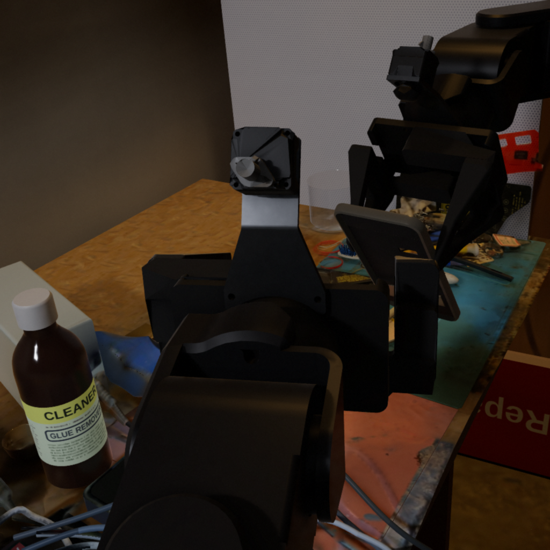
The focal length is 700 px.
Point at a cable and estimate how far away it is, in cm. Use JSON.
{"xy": [377, 543], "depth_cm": 48.3}
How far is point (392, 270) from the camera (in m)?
0.566
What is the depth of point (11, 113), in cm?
84.8
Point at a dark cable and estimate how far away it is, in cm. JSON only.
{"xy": [380, 513], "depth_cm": 49.9}
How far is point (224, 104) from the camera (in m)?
1.180
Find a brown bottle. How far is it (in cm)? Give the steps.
Position in the image: (62, 363)
Opposite edges: (26, 415), (97, 396)
Span in the image = sqrt((97 - 26)**2 + (415 - 396)**2) = 73 px
Physical span ~ 5.4 cm
Distance = focal length * physical span / span in the image = 700 * 5.4 / 73 = 51.8 cm
